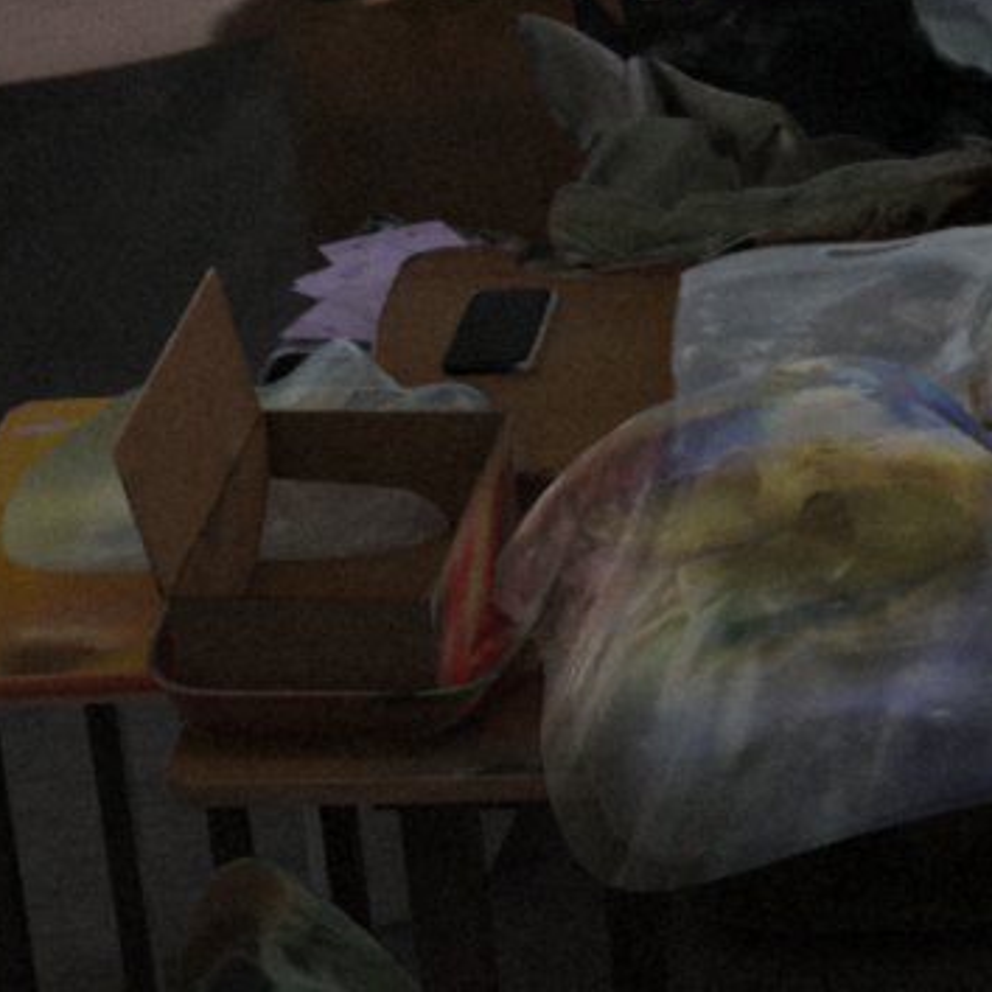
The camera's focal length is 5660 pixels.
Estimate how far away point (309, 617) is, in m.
4.16
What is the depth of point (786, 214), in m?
4.96
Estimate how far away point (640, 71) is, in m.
5.36
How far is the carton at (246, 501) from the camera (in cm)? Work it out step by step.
Real size ≈ 31.7 cm
Endpoints: (115, 438), (481, 616)
Size in pixels = sqrt((481 - 115)^2 + (616 - 438)^2) = 407 px
Distance from the camera = focal length * real size / size in pixels = 5660 * 31.7 / 407 = 440.8 cm
